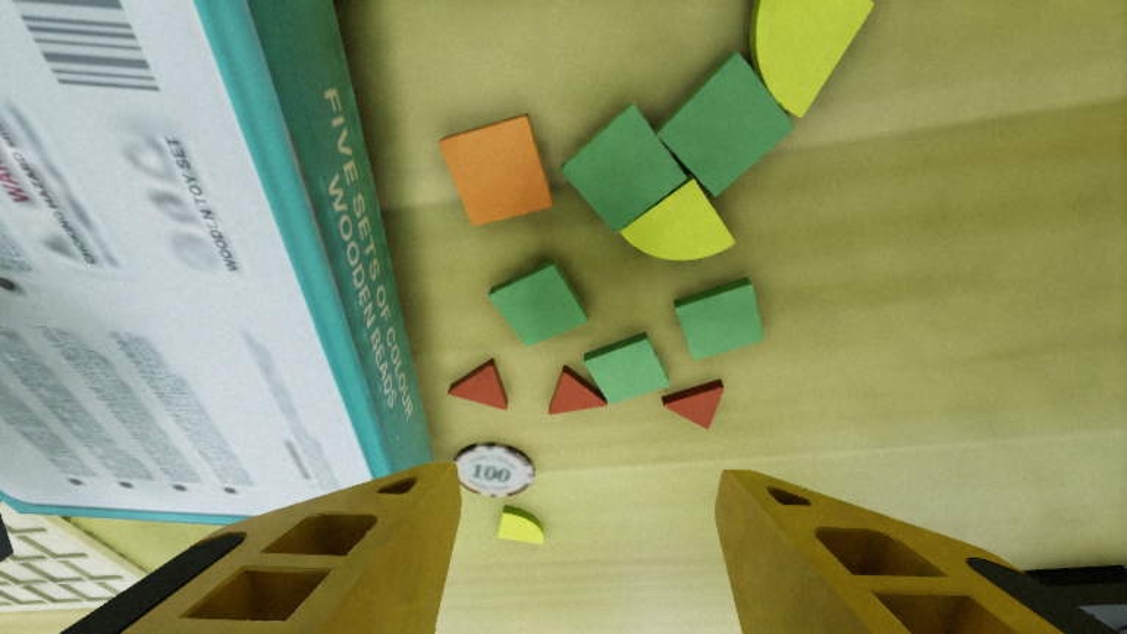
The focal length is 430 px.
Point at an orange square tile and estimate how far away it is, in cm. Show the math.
Location: (514, 163)
Edge pixels: (482, 125), (509, 217)
Apparent size = sqrt((509 - 482)**2 + (217 - 125)**2) = 96 px
Physical size ~ 2.6 cm
Depth = focal length * physical size / apparent size = 430 * 2.6 / 96 = 11.6 cm
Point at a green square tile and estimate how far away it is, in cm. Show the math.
Location: (734, 137)
Edge pixels: (694, 89), (757, 159)
Apparent size = sqrt((757 - 694)**2 + (159 - 89)**2) = 94 px
Physical size ~ 2.6 cm
Depth = focal length * physical size / apparent size = 430 * 2.6 / 94 = 11.9 cm
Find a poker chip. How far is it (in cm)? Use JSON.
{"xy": [474, 473], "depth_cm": 20.6}
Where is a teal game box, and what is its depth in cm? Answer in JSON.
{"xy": [317, 57], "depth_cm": 9.6}
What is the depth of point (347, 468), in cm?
15.4
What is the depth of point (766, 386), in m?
0.17
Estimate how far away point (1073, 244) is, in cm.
13.5
